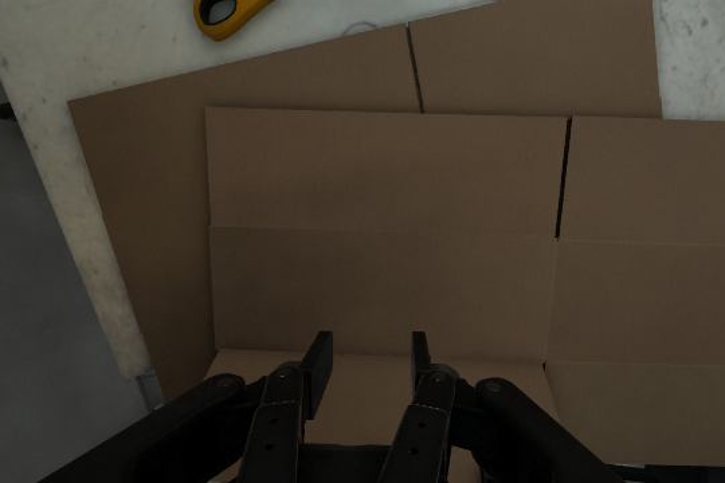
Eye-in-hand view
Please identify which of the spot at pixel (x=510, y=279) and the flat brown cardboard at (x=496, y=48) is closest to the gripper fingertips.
the spot at pixel (x=510, y=279)

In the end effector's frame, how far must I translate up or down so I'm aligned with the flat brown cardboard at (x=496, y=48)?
up: 20.9 cm

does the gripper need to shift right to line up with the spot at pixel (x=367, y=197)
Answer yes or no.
no

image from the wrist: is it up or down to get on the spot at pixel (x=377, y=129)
up

